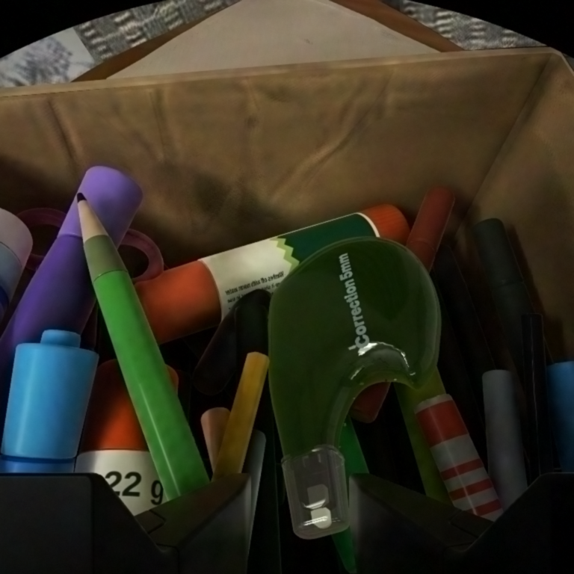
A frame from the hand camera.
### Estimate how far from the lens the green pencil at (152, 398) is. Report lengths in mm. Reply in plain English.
Somewhere near 115 mm.

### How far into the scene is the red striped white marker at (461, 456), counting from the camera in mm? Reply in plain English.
That's 140 mm.

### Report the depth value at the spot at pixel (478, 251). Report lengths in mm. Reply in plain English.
It's roughly 177 mm from the lens.

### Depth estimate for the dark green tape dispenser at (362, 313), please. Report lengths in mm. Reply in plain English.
Close to 138 mm.

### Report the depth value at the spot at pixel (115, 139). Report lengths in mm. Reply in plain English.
Estimated at 166 mm.

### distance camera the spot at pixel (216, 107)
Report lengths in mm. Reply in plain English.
Close to 162 mm.

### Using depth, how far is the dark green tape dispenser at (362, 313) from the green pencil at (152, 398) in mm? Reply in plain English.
Around 58 mm.

